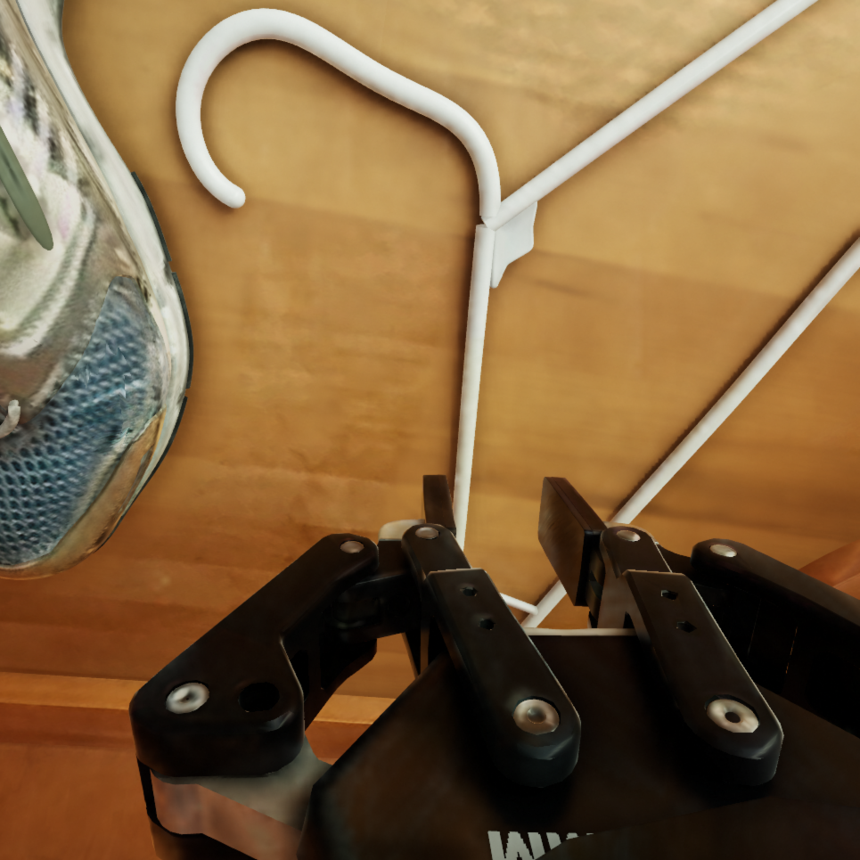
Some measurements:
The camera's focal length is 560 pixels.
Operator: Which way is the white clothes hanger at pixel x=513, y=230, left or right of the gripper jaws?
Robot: Right.
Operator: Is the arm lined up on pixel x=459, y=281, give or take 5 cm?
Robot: No.
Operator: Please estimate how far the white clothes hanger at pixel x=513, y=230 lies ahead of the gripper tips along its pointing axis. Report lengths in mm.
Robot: Approximately 46 mm.
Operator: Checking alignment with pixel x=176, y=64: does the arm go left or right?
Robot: Left.
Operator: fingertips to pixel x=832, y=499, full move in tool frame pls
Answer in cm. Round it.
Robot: 18 cm right, 4 cm down, 8 cm forward.
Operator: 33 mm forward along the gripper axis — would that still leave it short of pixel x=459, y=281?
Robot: Yes.
